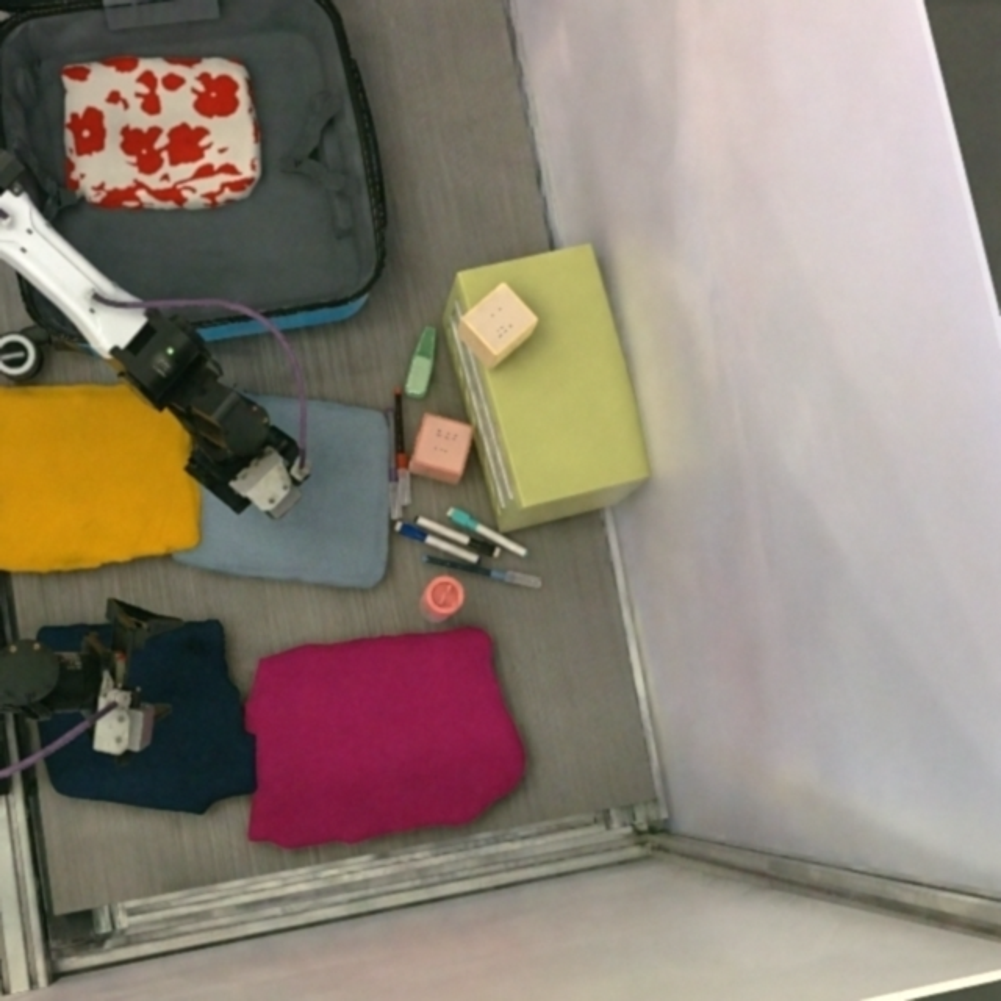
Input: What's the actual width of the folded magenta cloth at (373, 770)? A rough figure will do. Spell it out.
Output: One foot
